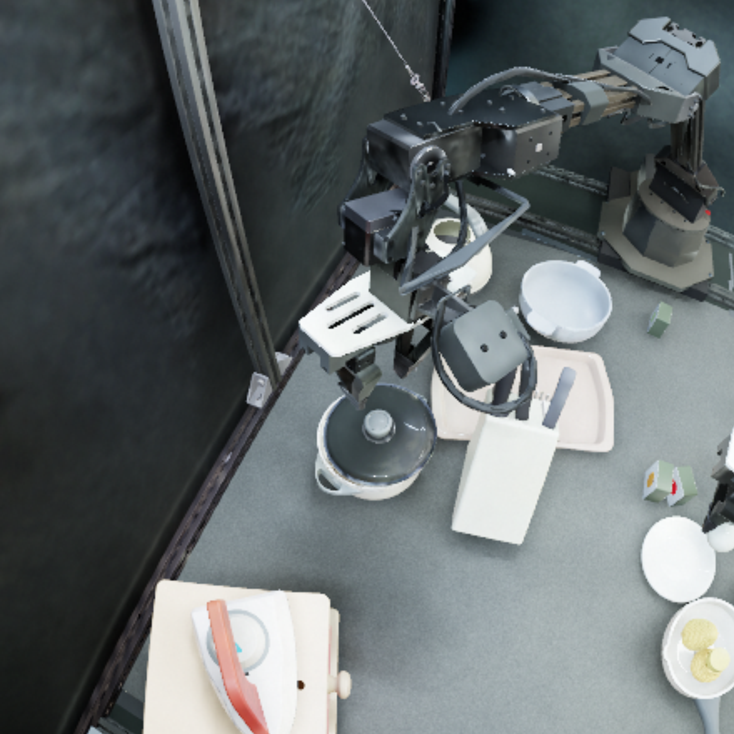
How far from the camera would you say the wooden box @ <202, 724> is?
325 millimetres
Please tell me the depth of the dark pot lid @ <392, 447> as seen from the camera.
501 millimetres
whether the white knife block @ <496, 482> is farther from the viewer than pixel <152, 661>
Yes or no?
yes
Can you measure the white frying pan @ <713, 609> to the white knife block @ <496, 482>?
302 millimetres
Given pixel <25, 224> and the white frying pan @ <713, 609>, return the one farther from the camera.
the white frying pan @ <713, 609>
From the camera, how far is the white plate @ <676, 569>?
482 millimetres
